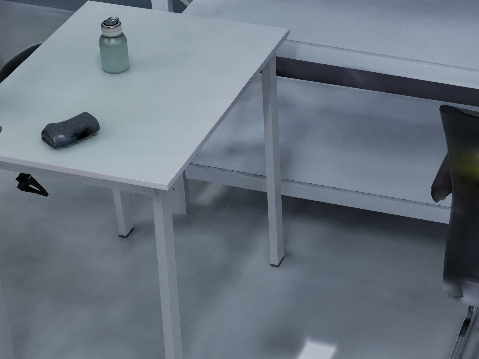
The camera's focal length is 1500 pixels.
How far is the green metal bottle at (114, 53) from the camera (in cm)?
385.7
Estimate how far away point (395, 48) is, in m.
4.192
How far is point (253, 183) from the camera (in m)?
4.543
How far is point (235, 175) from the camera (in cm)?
454.9
